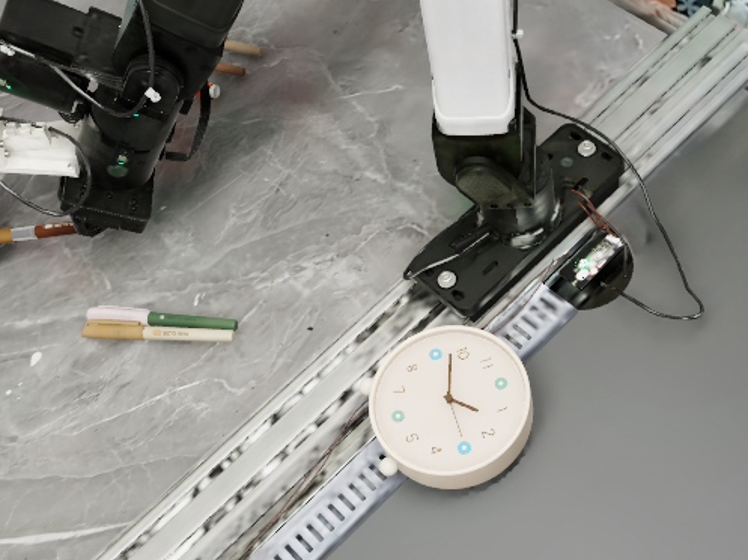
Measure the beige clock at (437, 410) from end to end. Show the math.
True span ≈ 12.2 cm
Opposite edges: (371, 427), (529, 388)
Span in pixels = √((529 − 371)² + (427 − 388)²) = 163 px
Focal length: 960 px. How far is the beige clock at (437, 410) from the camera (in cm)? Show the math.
Distance from the camera = focal length × true span / span in pixels = 960 × 12.2 / 163 = 71.9 cm
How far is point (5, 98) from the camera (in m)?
1.001
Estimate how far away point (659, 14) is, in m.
1.019
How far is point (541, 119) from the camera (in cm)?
89.4
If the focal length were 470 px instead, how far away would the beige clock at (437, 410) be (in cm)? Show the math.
Distance from the camera = focal length × true span / span in pixels = 470 × 12.2 / 163 = 35.2 cm
